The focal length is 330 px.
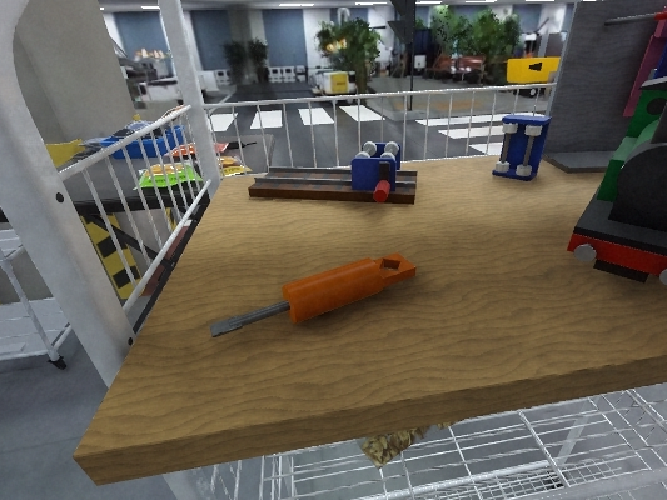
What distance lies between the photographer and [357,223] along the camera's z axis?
0.839 feet

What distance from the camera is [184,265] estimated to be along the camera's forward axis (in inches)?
8.58

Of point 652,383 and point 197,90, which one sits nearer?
point 652,383

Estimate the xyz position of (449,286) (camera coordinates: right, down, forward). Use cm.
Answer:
(6.5, 2.1, 18.0)

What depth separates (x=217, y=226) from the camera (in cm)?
26.5

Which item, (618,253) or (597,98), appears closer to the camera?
(618,253)

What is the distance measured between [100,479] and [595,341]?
0.670 feet

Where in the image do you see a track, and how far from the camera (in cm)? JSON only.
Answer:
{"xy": [366, 179], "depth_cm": 28.2}

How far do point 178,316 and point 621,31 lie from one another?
1.489 feet

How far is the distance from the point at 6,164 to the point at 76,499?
1.276 m

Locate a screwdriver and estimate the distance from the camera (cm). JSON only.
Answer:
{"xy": [358, 274], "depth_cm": 16.6}

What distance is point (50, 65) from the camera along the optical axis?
1349 mm

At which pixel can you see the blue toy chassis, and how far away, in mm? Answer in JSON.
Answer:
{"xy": [532, 134], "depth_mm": 291}

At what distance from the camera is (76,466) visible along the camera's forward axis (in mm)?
1049

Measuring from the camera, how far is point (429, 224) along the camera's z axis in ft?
0.809

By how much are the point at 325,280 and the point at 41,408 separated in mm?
1591

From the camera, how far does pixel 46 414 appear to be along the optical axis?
1.217m

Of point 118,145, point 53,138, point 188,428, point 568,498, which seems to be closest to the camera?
point 188,428

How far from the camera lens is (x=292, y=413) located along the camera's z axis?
0.404 ft

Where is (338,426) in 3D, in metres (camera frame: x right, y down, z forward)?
(0.002, 0.068, 0.126)

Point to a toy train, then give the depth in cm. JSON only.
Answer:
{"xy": [632, 254], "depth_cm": 14.3}
